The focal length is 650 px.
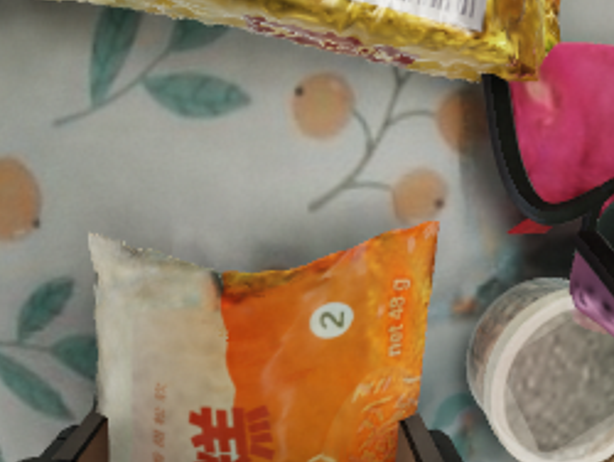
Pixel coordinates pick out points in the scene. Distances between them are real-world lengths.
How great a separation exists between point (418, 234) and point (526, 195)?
3.1 centimetres

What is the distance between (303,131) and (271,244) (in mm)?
37

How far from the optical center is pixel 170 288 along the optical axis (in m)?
0.17

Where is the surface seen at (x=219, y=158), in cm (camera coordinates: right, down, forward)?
(-2.8, -2.3, 20.4)

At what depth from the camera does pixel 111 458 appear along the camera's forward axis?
0.549ft

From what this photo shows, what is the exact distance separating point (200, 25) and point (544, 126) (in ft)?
0.37

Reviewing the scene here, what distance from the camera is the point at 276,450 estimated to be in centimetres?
15.0

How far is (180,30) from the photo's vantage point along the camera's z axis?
0.20 metres

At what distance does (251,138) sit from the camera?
20.4 cm

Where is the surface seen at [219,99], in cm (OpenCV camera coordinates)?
(-2.8, -4.2, 20.2)

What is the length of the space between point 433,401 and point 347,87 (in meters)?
0.11

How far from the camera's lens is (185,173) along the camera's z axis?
0.671 ft

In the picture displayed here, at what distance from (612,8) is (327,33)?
110 mm

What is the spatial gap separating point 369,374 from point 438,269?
0.06 metres

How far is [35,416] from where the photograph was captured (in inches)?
8.36

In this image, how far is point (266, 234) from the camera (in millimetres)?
207

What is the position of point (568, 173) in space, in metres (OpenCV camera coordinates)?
(0.077, -0.017, 0.179)

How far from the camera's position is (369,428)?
16.6cm
